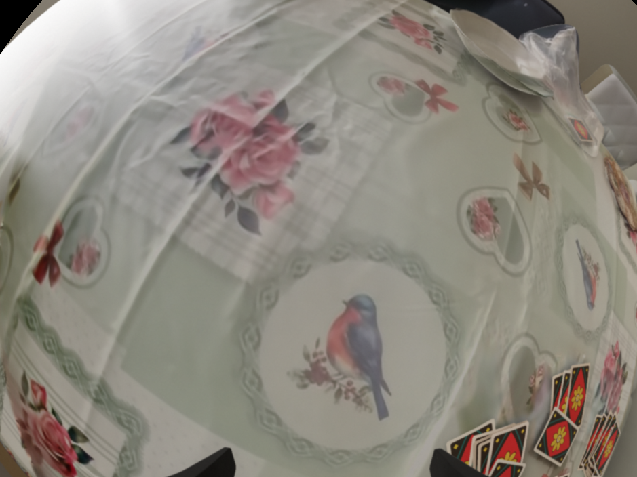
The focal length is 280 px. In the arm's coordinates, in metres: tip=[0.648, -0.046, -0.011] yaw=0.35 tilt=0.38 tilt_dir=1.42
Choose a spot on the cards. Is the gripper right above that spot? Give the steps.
Cards: pixel (515, 440)
Spot straight below the gripper: (313, 412)
Offset right in the image ≈ 0.194 m
Offset up in the image ≈ -0.061 m
Image right, in the arm's axes = (cos(yaw), sin(yaw)) = (cos(0.35), sin(0.35)) = (0.939, 0.343)
Image up, in the arm's axes = (-sin(yaw), cos(yaw)) = (-0.343, 0.939)
Move = offset right × image right + offset up × image up = 0.194 × (0.939, 0.343) + (-0.061) × (-0.343, 0.939) = (0.203, 0.009) m
Target = tip + move = (0.648, -0.046) + (0.203, 0.009) = (0.851, -0.037) m
Distance to move = √(0.203² + 0.009²) = 0.203 m
Lined up (within 0.02 m)? 0.203 ≥ 0.02, so no
